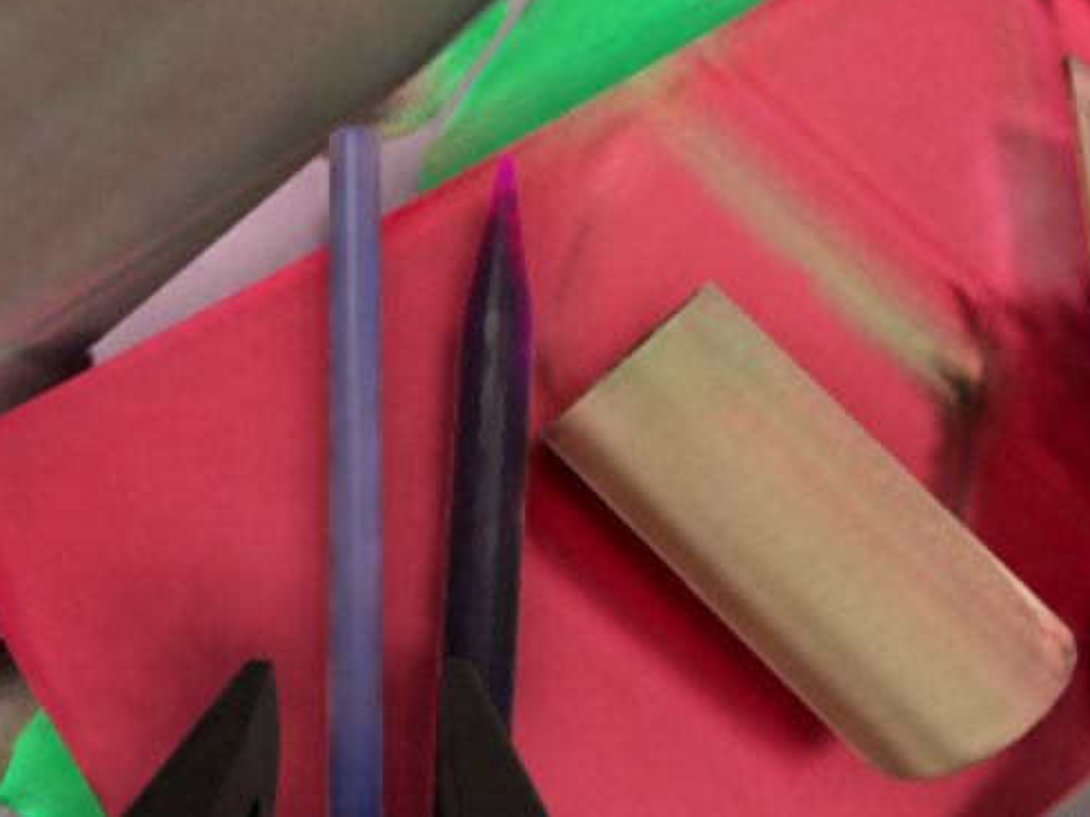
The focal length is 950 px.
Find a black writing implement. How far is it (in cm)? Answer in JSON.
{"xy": [494, 412], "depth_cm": 13.7}
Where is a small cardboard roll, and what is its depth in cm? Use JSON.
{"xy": [917, 602], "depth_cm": 12.3}
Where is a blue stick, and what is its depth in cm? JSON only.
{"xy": [359, 533], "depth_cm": 13.7}
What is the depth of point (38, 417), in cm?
14.1
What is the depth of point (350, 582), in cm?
13.6
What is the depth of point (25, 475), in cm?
14.1
